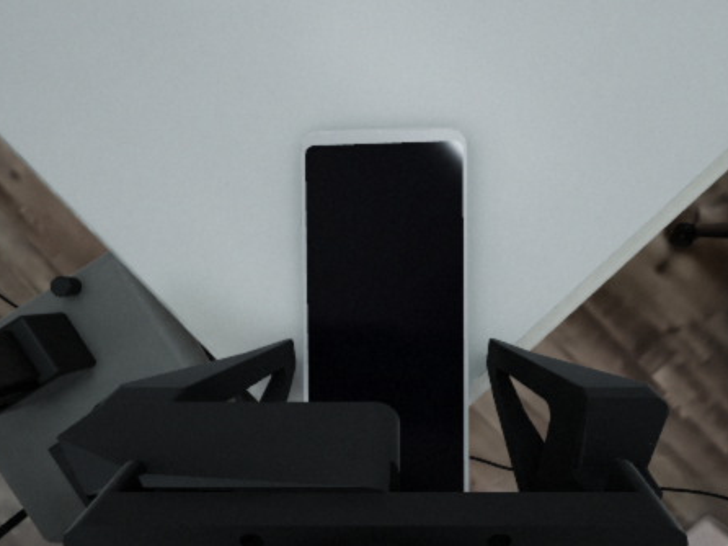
[request] Please state the horizontal and vertical adjustment that aligns the gripper's axis with the point at column 307, row 139.
[reply] left by 39 millimetres, up by 90 millimetres
[request] Which way should you move, and how far in each direction, so you point directly at the point at column 314, row 277?
[reply] left by 36 millimetres, up by 31 millimetres
[request] Please give the horizontal and the vertical move that line up the jaws with the point at column 397, row 255.
[reply] right by 3 millimetres, up by 40 millimetres
[request] What distance along the pointing axis separates the jaws from the point at column 307, row 139?
[reply] 38 millimetres
[request] Along the direction of approach, how far does the point at column 397, row 255 lie ahead of the tips?
[reply] 19 millimetres
[request] The point at column 314, row 277 is how far from the camera?
[reply] 162 millimetres
